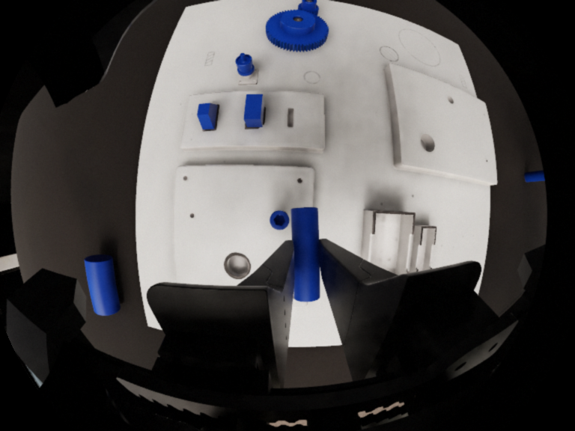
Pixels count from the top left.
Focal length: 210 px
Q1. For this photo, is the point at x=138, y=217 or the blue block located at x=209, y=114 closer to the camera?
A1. blue block located at x=209, y=114

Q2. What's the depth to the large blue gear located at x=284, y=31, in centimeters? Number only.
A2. 14.6

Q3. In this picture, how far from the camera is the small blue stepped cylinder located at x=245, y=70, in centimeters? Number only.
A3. 14.0

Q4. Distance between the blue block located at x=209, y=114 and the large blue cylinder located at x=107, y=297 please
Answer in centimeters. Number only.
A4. 19.8

